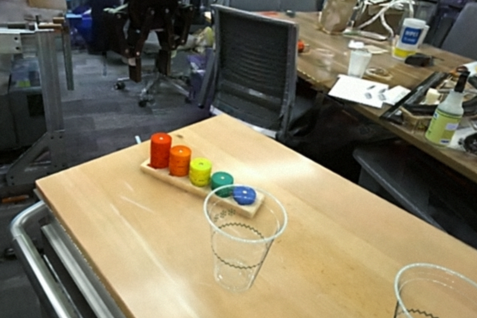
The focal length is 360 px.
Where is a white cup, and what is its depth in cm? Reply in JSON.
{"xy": [362, 60], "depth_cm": 162.6}
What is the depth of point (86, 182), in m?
0.61
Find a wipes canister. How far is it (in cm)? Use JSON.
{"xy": [409, 31], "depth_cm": 196.7}
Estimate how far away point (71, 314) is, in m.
0.43
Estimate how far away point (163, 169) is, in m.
0.64
